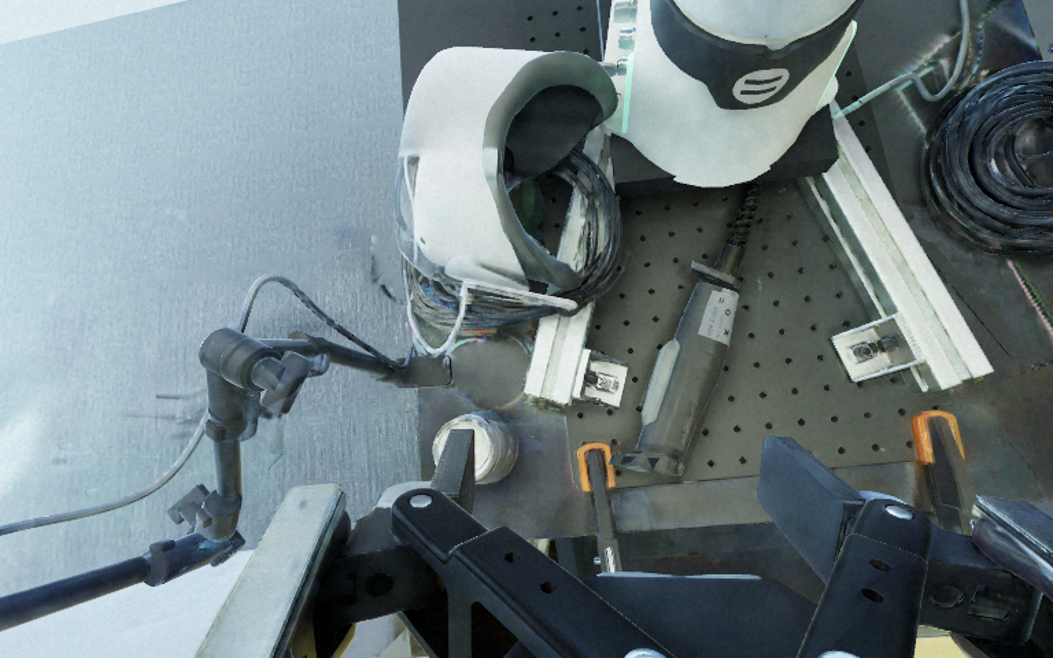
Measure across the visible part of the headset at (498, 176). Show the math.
Actual size ≈ 17.3 cm
Opposite edges: (476, 289), (523, 50)
Size in the image = √((523 - 476)² + (289 - 50)²) = 244 px
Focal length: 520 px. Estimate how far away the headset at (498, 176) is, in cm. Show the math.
Depth = focal length × actual size / size in the image = 520 × 17.3 / 244 = 36.9 cm
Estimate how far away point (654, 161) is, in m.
0.415
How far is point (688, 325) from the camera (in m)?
0.416
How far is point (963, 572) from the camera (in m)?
0.100
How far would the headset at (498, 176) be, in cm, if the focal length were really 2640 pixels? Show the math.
Depth = focal length × actual size / size in the image = 2640 × 17.3 / 244 = 187.2 cm
